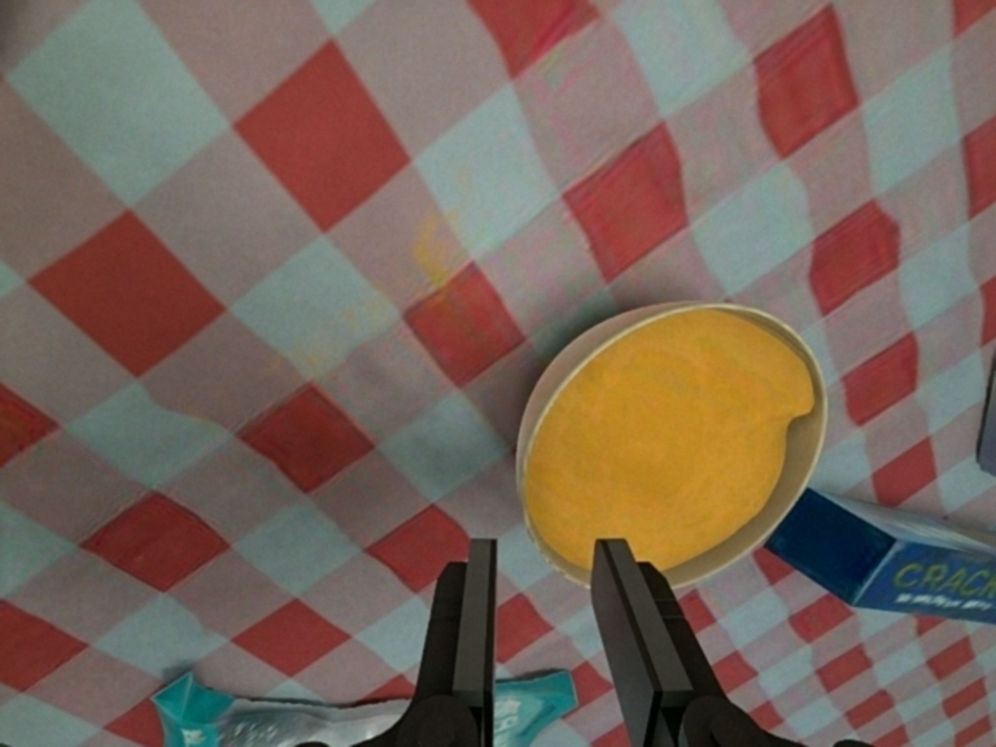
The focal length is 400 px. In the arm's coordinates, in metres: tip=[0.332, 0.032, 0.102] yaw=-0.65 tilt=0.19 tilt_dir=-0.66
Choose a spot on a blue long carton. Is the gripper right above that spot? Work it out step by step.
Blue long carton: at (942, 551)
Spot straight below the gripper: (484, 413)
Error right in the image ≈ 0.239 m
Error up in the image ≈ -0.083 m
Image right, in the arm's axes = (cos(yaw), sin(yaw)) = (cos(-0.65), sin(-0.65)) = (0.796, -0.605)
Image up, in the arm's axes = (-sin(yaw), cos(yaw)) = (0.605, 0.796)
Move = error right * image right + error up * image up = 0.239 * (0.796, -0.605) + (-0.083) * (0.605, 0.796) = (0.140, -0.211) m
New position = tip + move = (0.332, 0.032) + (0.140, -0.211) = (0.472, -0.179) m
Length of the move = sqrt(0.140^2 + (-0.211)^2) = 0.253 m
Lined up (within 0.02 m)? 0.253 >= 0.02, so no
